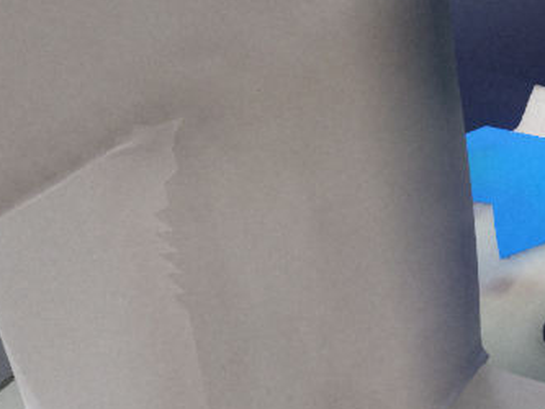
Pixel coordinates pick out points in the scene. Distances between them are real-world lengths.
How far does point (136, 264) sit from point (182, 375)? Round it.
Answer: 4 cm
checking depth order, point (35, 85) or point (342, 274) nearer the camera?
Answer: Point (35, 85)
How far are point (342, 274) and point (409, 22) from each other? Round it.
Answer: 8 cm
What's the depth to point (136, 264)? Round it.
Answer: 24 cm
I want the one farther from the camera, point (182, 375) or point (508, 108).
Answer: Point (508, 108)
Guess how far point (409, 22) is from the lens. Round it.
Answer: 27 cm
